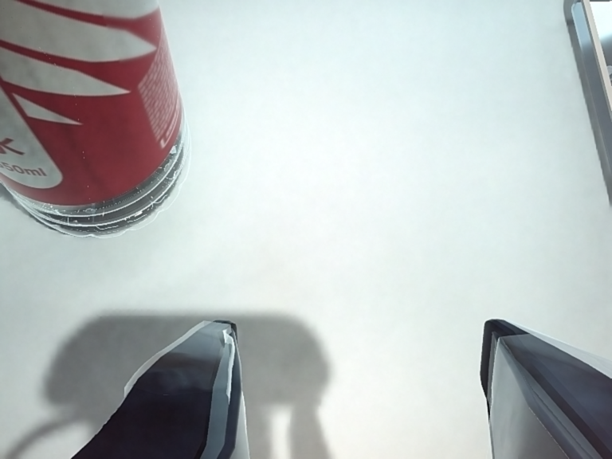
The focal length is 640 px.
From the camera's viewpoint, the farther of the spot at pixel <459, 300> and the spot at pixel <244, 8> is the spot at pixel <244, 8>.
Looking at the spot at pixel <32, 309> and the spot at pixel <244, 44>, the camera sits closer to the spot at pixel <32, 309>.
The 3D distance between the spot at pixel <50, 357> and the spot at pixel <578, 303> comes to 7.2 inches.
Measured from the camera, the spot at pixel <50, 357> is 8.2 inches away.
